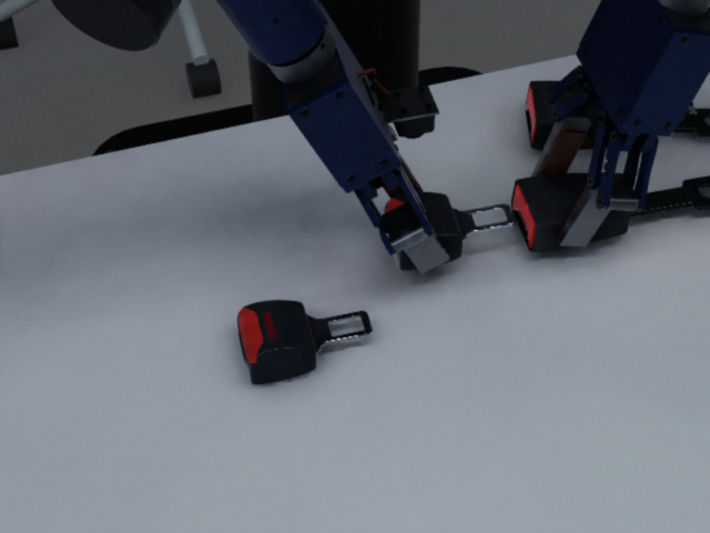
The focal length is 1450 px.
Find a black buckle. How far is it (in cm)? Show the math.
Pixel: (265, 352)
Edge pixels: (240, 347), (370, 321)
Apparent size = √((370 − 240)² + (347 − 321)²) = 133 px
Physical size ≈ 8.9 cm
Distance = focal length × physical size / apparent size = 1450 × 8.9 / 133 = 97.0 cm
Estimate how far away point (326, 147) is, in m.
0.865
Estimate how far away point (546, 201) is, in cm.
100.7
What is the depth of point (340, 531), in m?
0.879
